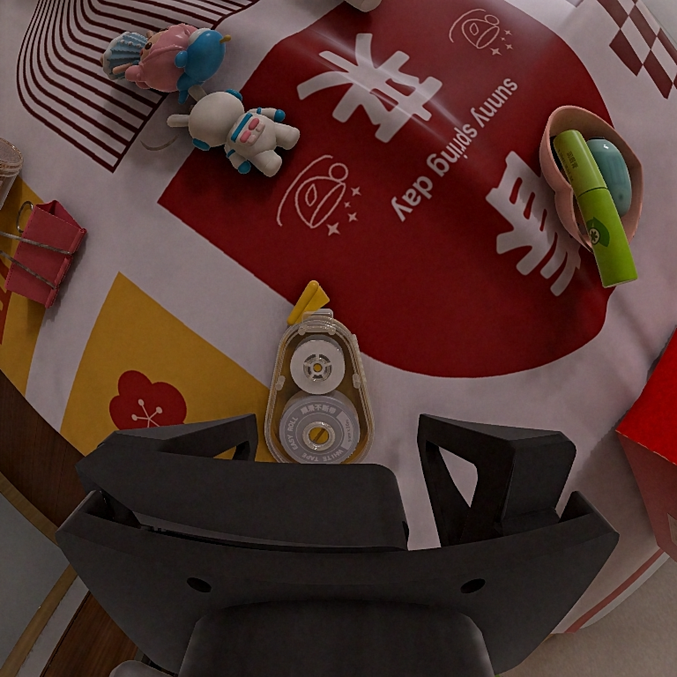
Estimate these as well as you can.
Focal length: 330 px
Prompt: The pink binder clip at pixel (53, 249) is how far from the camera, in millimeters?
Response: The camera is 118 mm from the pink binder clip at pixel (53, 249).

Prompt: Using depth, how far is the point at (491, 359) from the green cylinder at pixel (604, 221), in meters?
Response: Approximately 0.083 m.

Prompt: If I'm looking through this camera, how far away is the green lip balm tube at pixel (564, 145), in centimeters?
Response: Estimated at 10.6 cm.

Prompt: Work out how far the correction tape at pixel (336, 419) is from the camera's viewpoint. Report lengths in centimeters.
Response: The correction tape at pixel (336, 419) sits about 13.7 cm away.

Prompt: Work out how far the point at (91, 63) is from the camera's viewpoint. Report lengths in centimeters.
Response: 10.4 cm from the camera.

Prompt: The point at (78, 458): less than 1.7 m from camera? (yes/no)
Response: yes

